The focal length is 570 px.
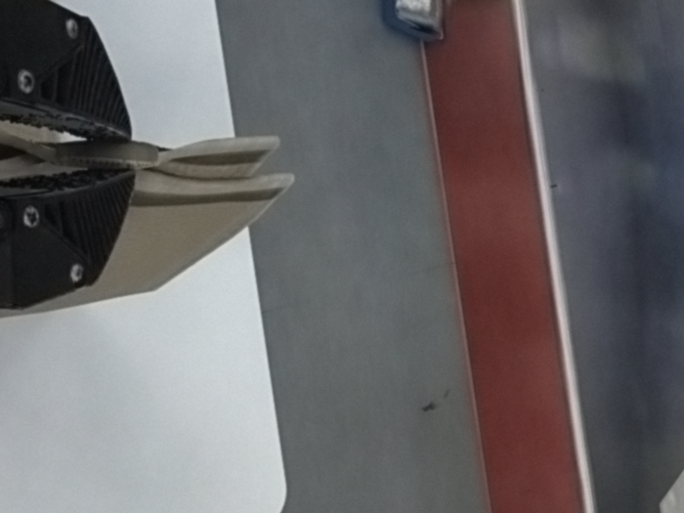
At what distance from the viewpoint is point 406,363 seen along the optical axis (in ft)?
6.956

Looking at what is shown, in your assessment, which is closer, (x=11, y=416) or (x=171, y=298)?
(x=11, y=416)

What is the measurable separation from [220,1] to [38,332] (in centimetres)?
135.4

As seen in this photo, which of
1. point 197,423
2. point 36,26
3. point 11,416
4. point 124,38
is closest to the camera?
point 36,26

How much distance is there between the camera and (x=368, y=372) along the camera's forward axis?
6.497ft

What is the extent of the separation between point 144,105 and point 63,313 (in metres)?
0.238

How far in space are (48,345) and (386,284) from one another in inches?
62.07

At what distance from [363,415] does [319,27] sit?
1319 mm

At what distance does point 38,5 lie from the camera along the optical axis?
124 millimetres

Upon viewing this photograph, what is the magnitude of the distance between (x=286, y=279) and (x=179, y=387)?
1.111 metres

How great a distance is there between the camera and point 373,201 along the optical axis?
203.6 centimetres

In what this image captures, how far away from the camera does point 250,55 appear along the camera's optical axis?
5.530 ft

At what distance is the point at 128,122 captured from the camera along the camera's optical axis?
184mm

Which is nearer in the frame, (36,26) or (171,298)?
(36,26)

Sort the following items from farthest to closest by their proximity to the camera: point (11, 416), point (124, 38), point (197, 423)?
point (197, 423)
point (124, 38)
point (11, 416)

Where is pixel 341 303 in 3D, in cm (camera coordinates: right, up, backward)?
(-0.5, -15.1, -190.5)

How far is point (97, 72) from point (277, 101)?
1.659 meters

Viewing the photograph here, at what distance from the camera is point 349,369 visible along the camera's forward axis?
1.917 metres

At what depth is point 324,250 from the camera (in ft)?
6.112

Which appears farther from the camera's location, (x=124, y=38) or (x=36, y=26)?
(x=124, y=38)

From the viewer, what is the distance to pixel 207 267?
0.668 metres

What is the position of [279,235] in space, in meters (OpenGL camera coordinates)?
(-0.193, 0.069, -1.737)

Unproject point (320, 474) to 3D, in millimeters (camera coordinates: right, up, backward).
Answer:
(-69, -669, -1813)
